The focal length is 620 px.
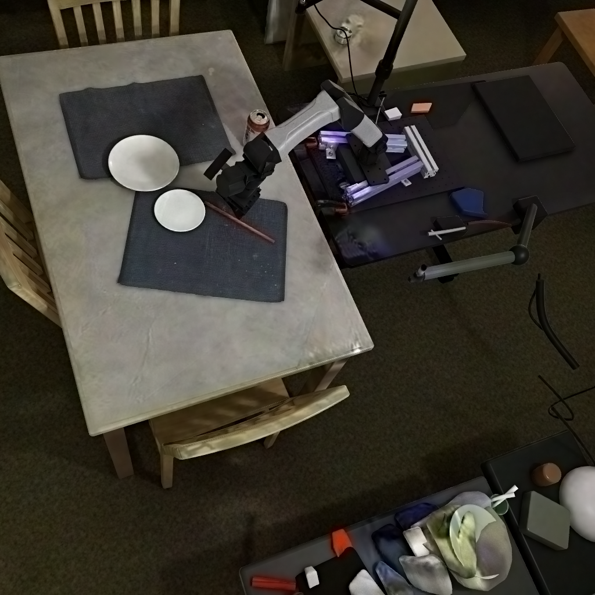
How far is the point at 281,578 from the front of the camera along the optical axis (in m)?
1.642

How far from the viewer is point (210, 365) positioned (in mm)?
1545

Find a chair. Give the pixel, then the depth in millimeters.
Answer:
(178, 427), 1762 millimeters

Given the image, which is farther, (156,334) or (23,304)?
(23,304)

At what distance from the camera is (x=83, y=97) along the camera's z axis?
1.834m

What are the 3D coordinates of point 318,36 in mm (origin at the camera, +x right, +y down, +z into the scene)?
(87, -1105, 2613)

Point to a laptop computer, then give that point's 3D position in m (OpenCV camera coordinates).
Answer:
[523, 117], at (0.791, -0.631, 2.160)

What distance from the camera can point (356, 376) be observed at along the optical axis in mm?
2429

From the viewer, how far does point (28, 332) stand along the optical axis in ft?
7.408

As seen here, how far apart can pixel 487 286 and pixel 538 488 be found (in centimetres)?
106.8

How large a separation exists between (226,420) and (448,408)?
40.82 inches

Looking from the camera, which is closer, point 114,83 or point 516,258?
point 516,258

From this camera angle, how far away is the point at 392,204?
190.3 centimetres

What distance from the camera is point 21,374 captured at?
7.174 feet

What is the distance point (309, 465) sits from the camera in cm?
223.9

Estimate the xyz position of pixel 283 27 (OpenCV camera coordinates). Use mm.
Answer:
(-69, -1360, 3097)

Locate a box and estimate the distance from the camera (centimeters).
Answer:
(540, 521), 179.4 centimeters

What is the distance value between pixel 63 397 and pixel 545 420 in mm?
1869

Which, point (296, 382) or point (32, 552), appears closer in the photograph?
point (32, 552)

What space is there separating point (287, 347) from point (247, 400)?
1.026 ft
